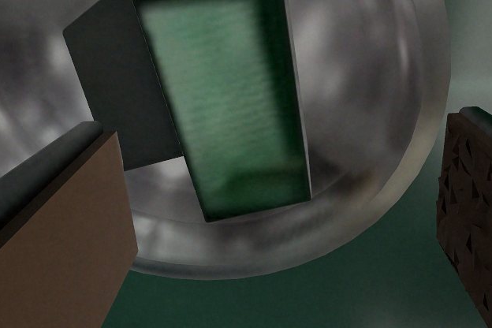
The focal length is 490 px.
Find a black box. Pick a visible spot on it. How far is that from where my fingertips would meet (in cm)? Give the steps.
Where the fingertips would meet: at (284, 184), depth ~ 9.0 cm
Black box: at (230, 128), depth ~ 17.2 cm
Ahead = object depth - fingertip depth = 17.2 - 9.0 = 8.2 cm
Right of the fingertips ~ -2.2 cm
Down from the fingertips ~ -1.8 cm
Straight-line distance = sqrt(ahead**2 + right**2 + down**2) = sqrt(8.2**2 + (-2.2)**2 + (-1.8)**2) = 8.7 cm
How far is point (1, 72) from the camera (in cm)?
19.3
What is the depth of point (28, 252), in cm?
5.4
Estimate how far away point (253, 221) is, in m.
0.241
